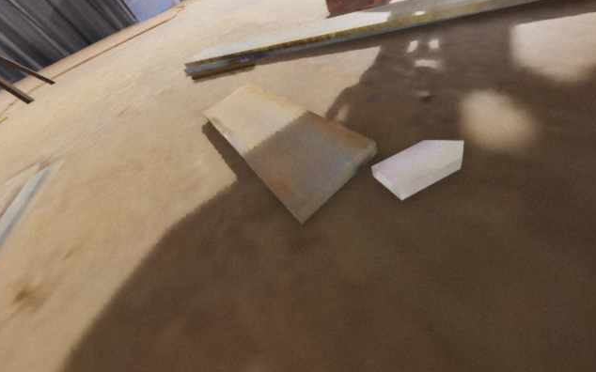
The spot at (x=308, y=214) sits 10.0cm from the camera.
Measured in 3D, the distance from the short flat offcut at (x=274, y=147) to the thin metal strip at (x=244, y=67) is 19.0cm.
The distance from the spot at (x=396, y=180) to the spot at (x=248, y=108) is 13.3cm.
